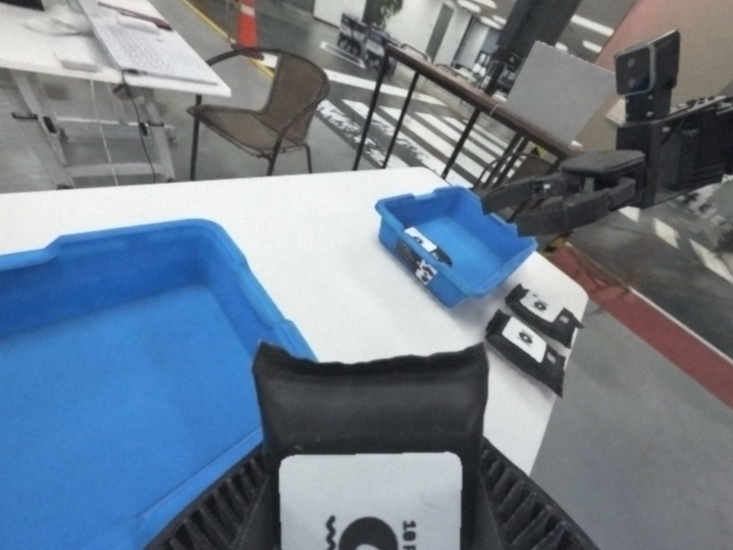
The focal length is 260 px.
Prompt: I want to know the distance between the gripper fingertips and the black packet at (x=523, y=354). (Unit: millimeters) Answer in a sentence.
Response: The black packet at (x=523, y=354) is located 346 mm from the end effector's fingertips.

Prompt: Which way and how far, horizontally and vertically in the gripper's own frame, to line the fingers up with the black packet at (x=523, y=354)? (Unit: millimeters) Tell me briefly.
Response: Go 200 mm right and 148 mm down.

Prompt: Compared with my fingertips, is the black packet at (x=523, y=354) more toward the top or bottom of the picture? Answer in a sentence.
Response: The black packet at (x=523, y=354) is closer to the top edge than the fingertips.

